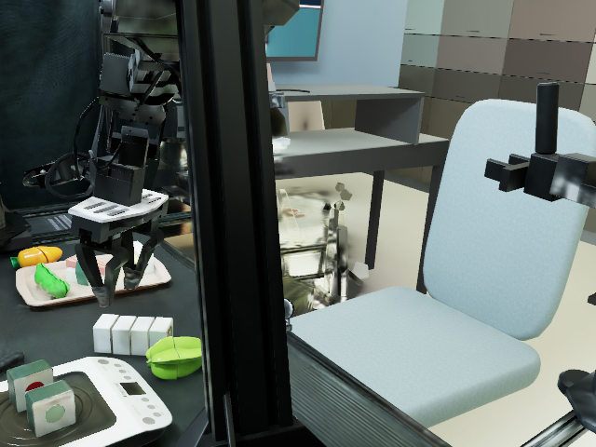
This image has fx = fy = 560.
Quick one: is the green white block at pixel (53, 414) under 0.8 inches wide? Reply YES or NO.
NO.

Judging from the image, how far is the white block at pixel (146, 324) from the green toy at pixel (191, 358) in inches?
Estimated: 3.5 inches.

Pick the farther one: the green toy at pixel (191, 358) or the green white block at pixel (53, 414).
The farther one is the green toy.

